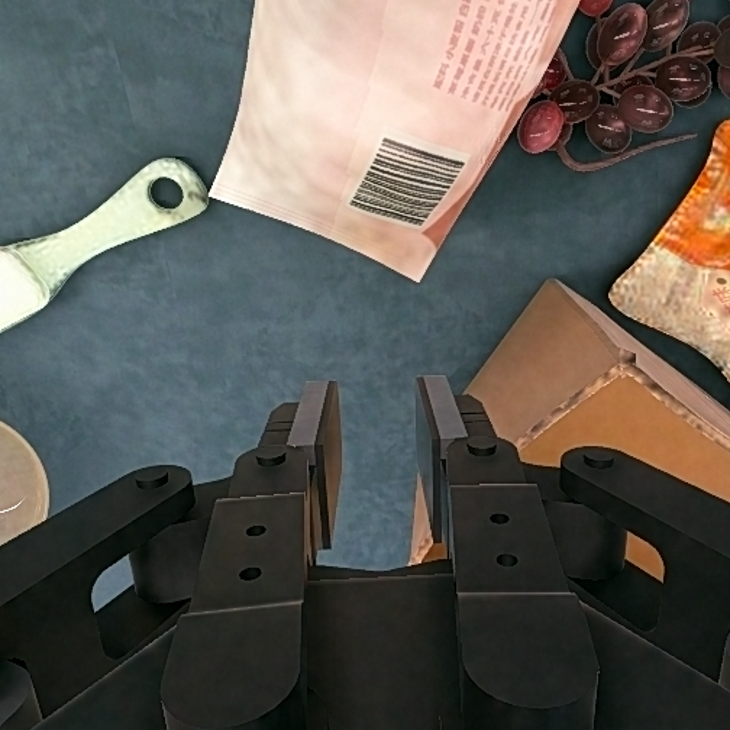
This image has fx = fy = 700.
### Please verify whether the lens is less than 0.6 m from the dark red grapes located at (551, 120).
Yes

### From where this photo was taken, how far away is the pale pink snack bag located at (384, 54) (m)? Number only.
0.22

### Which is at a greater distance from the camera, the surface at (355, 154) or the surface at (102, 422)?
surface at (102, 422)

